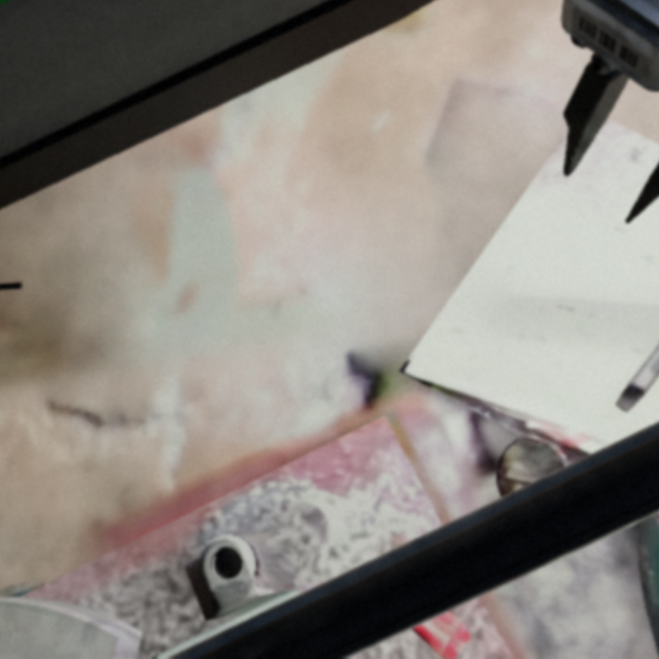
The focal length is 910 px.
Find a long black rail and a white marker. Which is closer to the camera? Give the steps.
Long black rail: pixel (338, 633), depth ≈ 39.9 cm
White marker: pixel (646, 374), depth ≈ 51.0 cm
Compare the depths: 39.9 < 51.0
Closer: long black rail
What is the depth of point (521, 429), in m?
0.53
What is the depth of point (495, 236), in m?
0.56
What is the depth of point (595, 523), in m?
0.38
